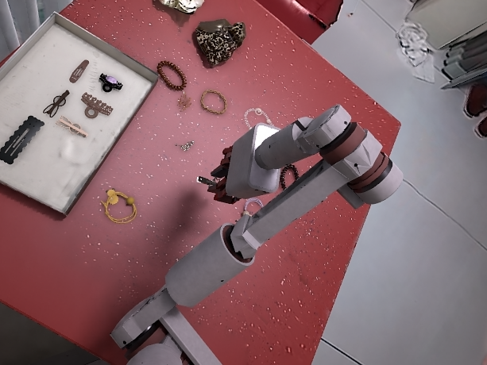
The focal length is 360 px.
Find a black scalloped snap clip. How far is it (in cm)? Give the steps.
Position in the image: (30, 120)
Edge pixels: (3, 160), (37, 118)
Apparent size = √((37 - 3)² + (160 - 118)²) = 54 px
True size ≈ 8.4 cm
Distance from the camera = focal length · true size / apparent size = 360 · 8.4 / 54 = 56.0 cm
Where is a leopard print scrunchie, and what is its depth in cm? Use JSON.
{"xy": [218, 47], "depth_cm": 74.6}
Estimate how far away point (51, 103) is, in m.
0.624
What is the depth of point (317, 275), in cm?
74.3
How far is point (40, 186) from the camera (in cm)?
58.3
